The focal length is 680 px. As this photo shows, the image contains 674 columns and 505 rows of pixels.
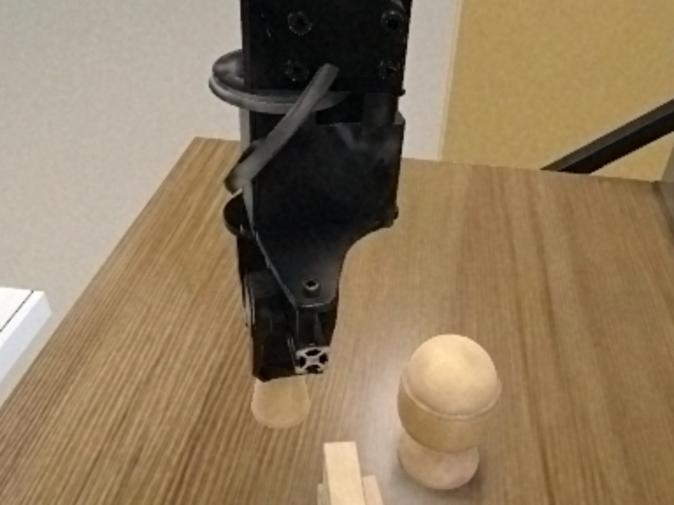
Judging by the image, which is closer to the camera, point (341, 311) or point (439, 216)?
point (341, 311)

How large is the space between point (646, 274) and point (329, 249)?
1.169 ft

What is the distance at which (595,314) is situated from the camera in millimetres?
444

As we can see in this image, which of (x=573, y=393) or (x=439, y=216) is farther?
(x=439, y=216)

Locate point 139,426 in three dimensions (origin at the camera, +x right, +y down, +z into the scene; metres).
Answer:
(-0.106, 0.094, 0.362)

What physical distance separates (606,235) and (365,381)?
0.247 meters

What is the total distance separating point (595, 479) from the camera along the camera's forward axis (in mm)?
340

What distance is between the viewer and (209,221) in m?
0.522

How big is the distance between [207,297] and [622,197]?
1.163 feet

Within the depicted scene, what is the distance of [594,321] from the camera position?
0.438 meters

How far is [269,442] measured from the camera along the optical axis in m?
0.355

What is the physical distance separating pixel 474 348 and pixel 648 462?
0.128 metres

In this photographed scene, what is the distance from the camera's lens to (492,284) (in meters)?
0.467

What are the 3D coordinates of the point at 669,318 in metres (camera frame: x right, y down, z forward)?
(0.221, 0.044, 0.443)

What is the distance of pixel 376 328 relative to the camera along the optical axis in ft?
1.406

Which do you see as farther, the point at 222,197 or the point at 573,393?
the point at 222,197

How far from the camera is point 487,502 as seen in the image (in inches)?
12.91
